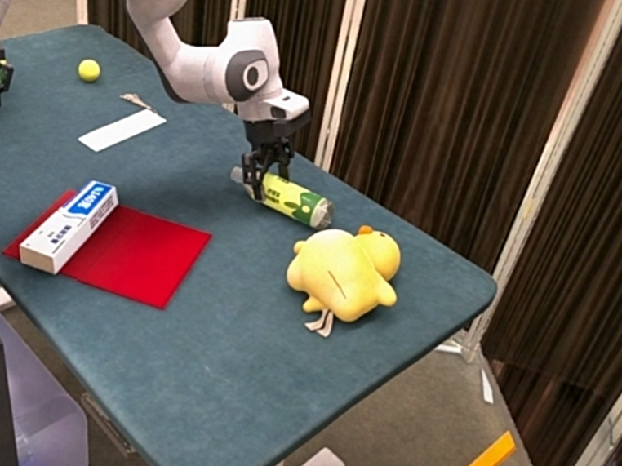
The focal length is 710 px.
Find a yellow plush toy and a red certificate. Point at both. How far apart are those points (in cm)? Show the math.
Yellow plush toy: pixel (342, 268), depth ≈ 112.2 cm
Red certificate: pixel (120, 256), depth ≈ 122.6 cm
Gap in the image plane ≈ 37.0 cm
Depth gap = 122.6 - 112.2 = 10.4 cm
Total distance = √(gap in the image plane² + depth gap²) = √(37.0² + 10.4²) = 38.4 cm
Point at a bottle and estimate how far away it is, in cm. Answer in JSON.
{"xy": [318, 211], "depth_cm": 131.8}
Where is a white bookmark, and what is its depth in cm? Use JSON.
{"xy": [99, 137], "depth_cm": 154.9}
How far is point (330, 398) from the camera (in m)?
1.023
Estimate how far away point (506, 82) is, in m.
1.699
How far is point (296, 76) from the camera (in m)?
2.139
